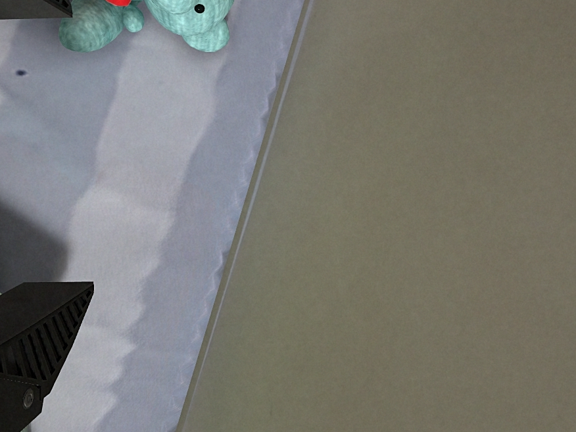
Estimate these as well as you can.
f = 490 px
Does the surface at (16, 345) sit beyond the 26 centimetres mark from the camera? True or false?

False

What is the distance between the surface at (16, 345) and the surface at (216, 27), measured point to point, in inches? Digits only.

8.9

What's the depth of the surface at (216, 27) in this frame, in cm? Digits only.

29.9

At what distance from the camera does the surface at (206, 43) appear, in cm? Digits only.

30.5

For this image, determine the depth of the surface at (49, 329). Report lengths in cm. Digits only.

15.3

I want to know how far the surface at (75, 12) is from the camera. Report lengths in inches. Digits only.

9.8

